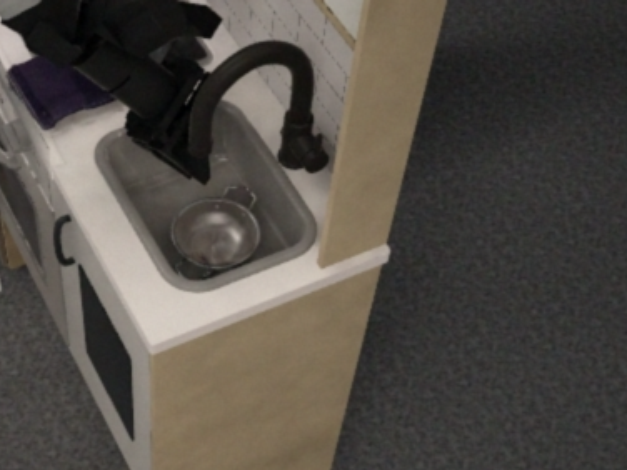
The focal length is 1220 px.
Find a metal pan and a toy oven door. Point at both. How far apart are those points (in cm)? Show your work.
Metal pan: at (205, 224), depth ≈ 139.5 cm
Toy oven door: at (24, 214), depth ≈ 169.5 cm
Difference in the image plane ≈ 23.7 cm
Depth difference = 169.5 − 139.5 = 30.0 cm
Distance = √(difference in the image plane² + depth difference²) = √(23.7² + 30.0²) = 38.2 cm
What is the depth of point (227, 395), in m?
1.414
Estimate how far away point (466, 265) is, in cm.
207.2
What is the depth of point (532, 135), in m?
2.237
